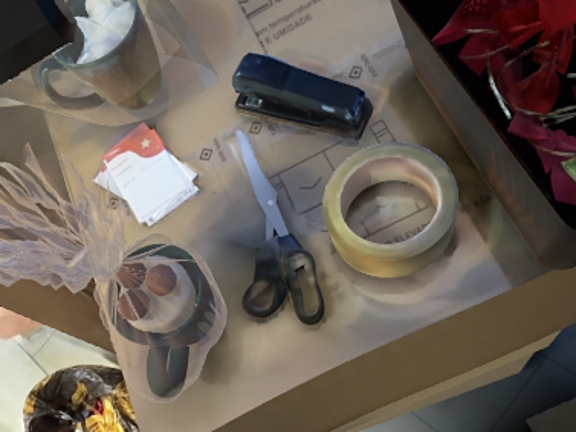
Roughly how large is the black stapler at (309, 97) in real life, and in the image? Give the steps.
True span: about 13.3 cm
Opposite edges: (232, 79), (372, 112)
Apparent span = sqrt((372 - 232)^2 + (112 - 79)^2) = 144 px
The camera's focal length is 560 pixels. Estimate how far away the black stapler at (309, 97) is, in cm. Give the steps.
Distance = focal length * true span / apparent span = 560 * 13.3 / 144 = 51.7 cm
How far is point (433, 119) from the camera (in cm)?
50.4
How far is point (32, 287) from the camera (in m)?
0.872
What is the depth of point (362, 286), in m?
0.481
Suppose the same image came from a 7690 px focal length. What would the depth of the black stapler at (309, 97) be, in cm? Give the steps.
Distance = focal length * true span / apparent span = 7690 * 13.3 / 144 = 710.3 cm
